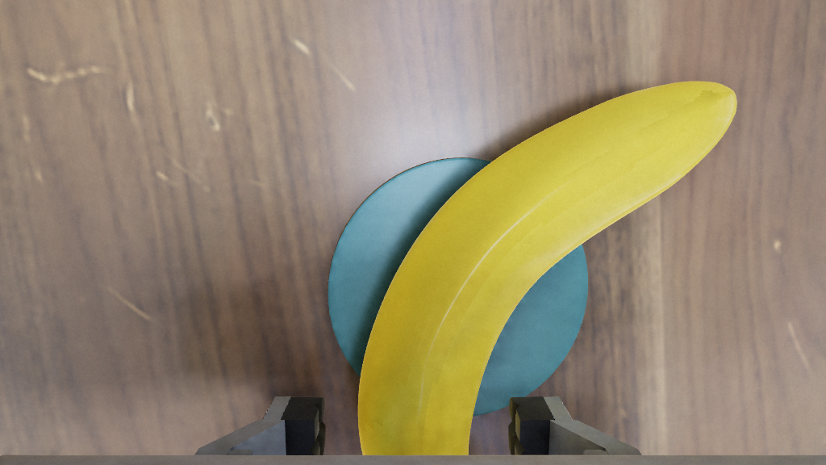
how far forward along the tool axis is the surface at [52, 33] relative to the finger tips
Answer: 1.0 centimeters.
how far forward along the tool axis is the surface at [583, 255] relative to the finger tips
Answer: 2.4 centimeters.
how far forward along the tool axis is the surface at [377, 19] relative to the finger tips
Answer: 2.2 centimeters.
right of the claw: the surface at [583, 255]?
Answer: Yes.
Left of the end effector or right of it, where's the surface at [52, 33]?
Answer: Left.
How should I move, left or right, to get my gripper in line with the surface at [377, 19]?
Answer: Left.
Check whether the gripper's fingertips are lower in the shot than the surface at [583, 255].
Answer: Yes.
